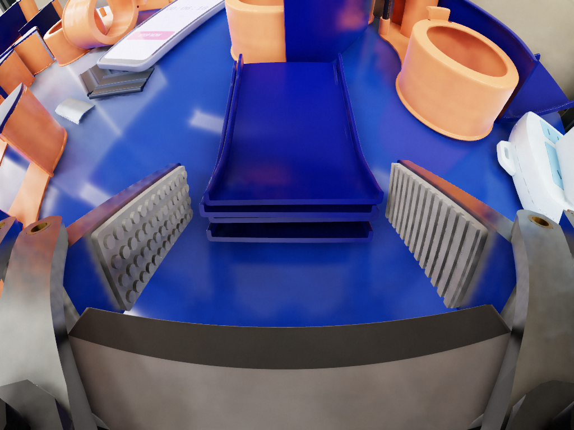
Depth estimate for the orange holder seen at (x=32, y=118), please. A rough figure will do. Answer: 11 centimetres
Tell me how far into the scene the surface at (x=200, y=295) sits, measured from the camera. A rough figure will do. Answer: 11 centimetres
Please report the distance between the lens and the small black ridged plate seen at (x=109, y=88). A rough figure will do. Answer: 16 centimetres
